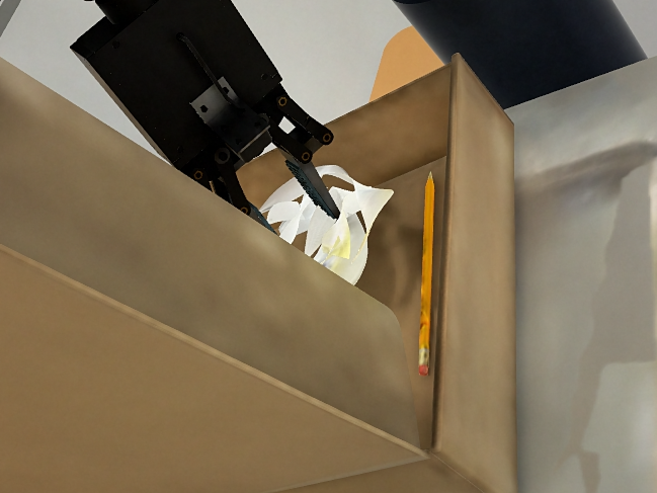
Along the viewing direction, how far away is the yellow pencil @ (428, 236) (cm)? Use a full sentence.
The estimated depth of the yellow pencil @ (428, 236) from the camera is 70.0 cm.
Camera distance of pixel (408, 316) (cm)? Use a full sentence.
Pixel (408, 316) appears at a camera distance of 67.4 cm.
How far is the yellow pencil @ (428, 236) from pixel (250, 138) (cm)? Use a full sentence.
The distance separating the yellow pencil @ (428, 236) and pixel (250, 138) is roughly 18.5 cm.
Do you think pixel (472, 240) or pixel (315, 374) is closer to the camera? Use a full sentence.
Of pixel (472, 240) and pixel (315, 374), the lower depth value goes to pixel (315, 374).
